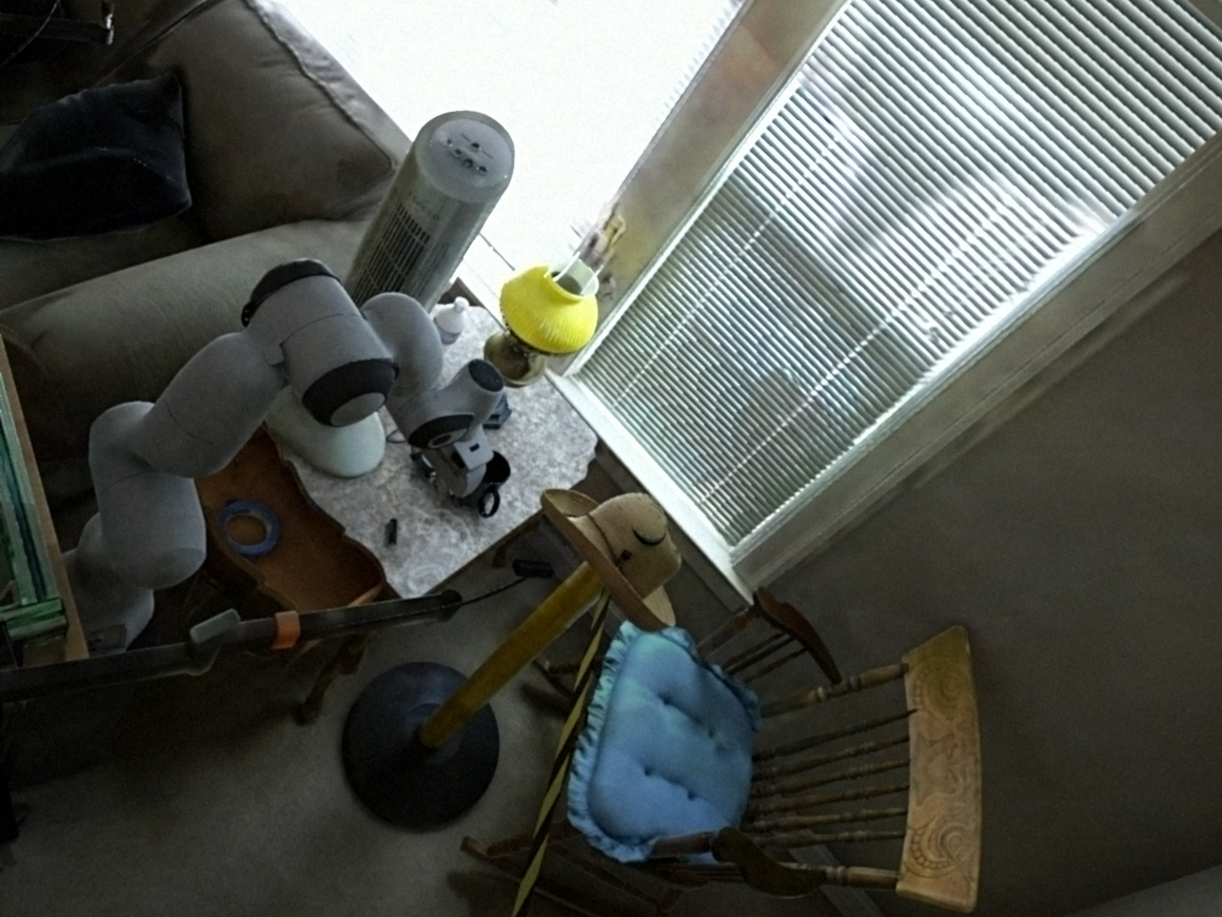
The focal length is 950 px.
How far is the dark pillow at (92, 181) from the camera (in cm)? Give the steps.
Physical size ≈ 28.8 cm
Endpoints: (82, 90), (98, 235)
Size in pixels = √((98 − 82)² + (235 − 90)²) = 146 px
Distance = focal length × physical size ÷ size in pixels = 950 × 28.8 ÷ 146 = 187.4 cm
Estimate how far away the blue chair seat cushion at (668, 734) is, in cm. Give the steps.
Physical size ≈ 47.3 cm
Endpoints: (646, 860), (687, 631)
Size in pixels = √((687 − 646)² + (860 − 631)²) = 233 px
Distance = focal length × physical size ÷ size in pixels = 950 × 47.3 ÷ 233 = 192.9 cm
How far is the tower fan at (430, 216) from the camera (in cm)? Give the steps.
Physical size ≈ 15.1 cm
Endpoints: (385, 193), (475, 240)
Size in pixels = √((475 − 385)² + (240 − 193)²) = 102 px
Distance = focal length × physical size ÷ size in pixels = 950 × 15.1 ÷ 102 = 140.6 cm
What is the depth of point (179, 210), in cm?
195.3
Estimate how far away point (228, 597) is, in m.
1.653
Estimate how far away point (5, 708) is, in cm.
104.2
